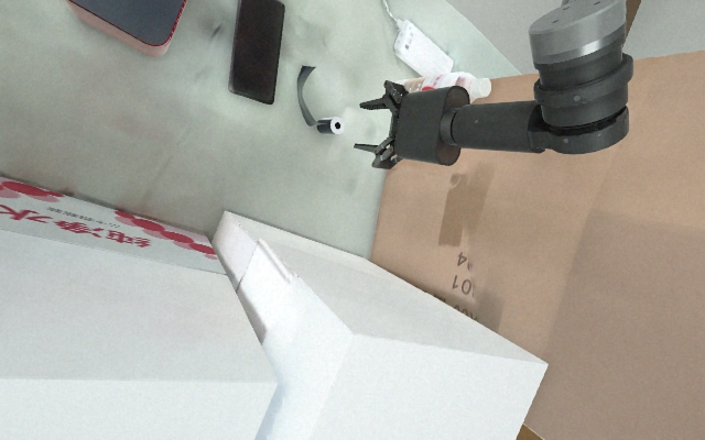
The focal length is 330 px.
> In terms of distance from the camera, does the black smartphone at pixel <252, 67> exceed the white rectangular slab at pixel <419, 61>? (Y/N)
N
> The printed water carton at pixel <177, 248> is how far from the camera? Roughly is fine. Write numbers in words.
eighteen inches
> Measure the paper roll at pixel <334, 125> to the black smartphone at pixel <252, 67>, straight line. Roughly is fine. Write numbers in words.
seven inches
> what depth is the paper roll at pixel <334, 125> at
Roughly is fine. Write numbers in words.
twenty-four inches
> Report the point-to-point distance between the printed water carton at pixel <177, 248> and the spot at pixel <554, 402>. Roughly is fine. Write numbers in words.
twenty-two inches
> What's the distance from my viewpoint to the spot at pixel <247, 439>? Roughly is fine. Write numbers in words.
ten inches
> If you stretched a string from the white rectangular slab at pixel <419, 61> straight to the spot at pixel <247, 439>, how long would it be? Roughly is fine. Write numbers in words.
twenty-nine inches
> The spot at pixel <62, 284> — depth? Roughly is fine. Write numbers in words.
ten inches
